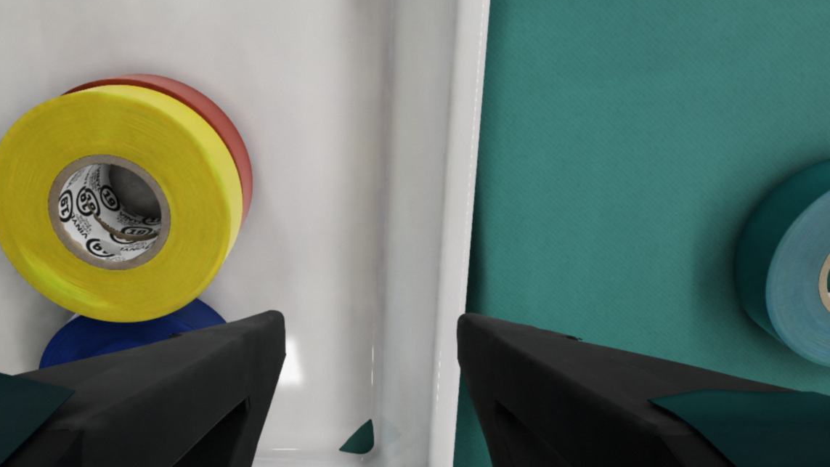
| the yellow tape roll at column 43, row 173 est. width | 74mm |
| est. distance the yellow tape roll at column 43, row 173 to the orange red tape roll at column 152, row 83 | 42mm |
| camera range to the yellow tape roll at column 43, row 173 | 179mm |
